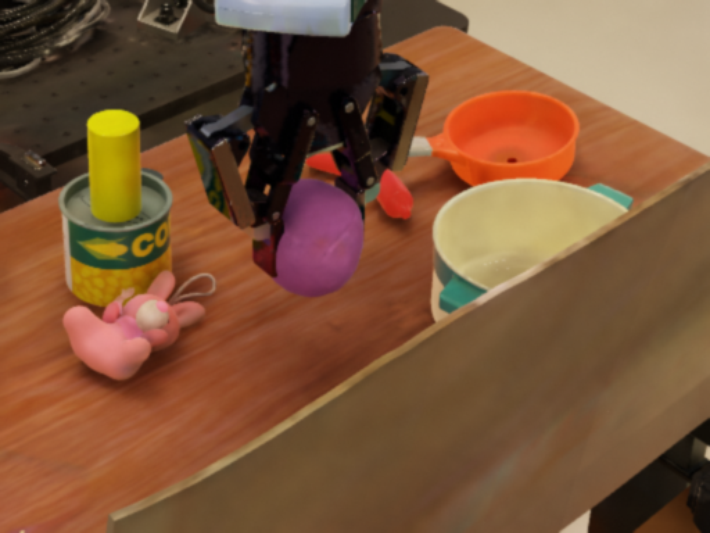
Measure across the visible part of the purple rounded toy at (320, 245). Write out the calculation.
True span ≈ 6.2 cm
Opposite edges: (312, 296), (330, 184)
Apparent span = sqrt((330 - 312)^2 + (296 - 184)^2) = 113 px
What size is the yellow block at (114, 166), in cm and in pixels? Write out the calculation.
True span ≈ 6.4 cm
Opposite edges: (113, 109), (116, 221)
Apparent span = sqrt((116 - 113)^2 + (221 - 109)^2) = 112 px
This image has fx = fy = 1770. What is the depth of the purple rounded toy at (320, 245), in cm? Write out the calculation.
Depth = focal length * true span / apparent span = 1770 * 6.2 / 113 = 97.1 cm
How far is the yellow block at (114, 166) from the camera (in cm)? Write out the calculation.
Depth = focal length * true span / apparent span = 1770 * 6.4 / 112 = 101.1 cm
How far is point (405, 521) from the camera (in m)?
0.876
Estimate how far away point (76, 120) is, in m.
1.277
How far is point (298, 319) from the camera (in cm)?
103.7
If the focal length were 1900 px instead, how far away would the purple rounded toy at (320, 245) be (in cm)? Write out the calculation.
Depth = focal length * true span / apparent span = 1900 * 6.2 / 113 = 104.2 cm
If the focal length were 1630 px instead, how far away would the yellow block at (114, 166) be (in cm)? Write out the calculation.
Depth = focal length * true span / apparent span = 1630 * 6.4 / 112 = 93.1 cm
